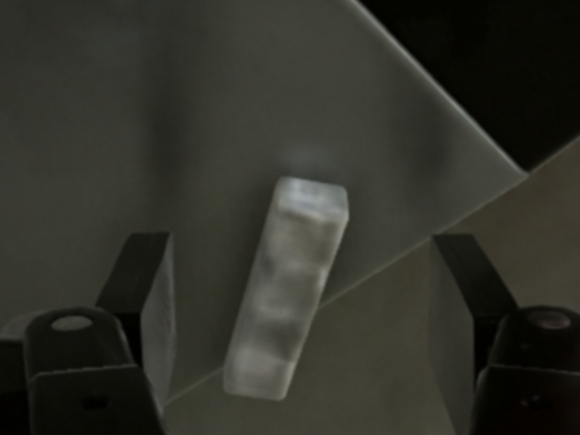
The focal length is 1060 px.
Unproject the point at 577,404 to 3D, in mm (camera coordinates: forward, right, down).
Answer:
(96, 26, 17)

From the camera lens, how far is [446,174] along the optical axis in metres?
0.17

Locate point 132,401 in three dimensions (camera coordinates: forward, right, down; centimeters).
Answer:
(9.6, -1.4, 1.7)

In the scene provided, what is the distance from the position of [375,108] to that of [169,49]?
0.03 metres

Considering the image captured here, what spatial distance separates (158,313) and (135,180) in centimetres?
3.3

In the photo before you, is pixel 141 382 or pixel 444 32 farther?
pixel 444 32

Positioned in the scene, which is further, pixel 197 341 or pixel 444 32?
pixel 197 341

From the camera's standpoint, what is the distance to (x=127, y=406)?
3.75 inches

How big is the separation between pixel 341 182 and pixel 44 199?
0.05 m

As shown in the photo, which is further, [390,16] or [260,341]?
[260,341]

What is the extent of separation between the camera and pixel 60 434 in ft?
0.30

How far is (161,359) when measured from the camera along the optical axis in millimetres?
153

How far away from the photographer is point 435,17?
157mm

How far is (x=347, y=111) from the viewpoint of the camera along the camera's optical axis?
165 mm

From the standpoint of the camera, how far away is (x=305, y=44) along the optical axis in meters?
0.16

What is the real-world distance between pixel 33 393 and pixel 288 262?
81mm

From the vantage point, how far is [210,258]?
186 mm
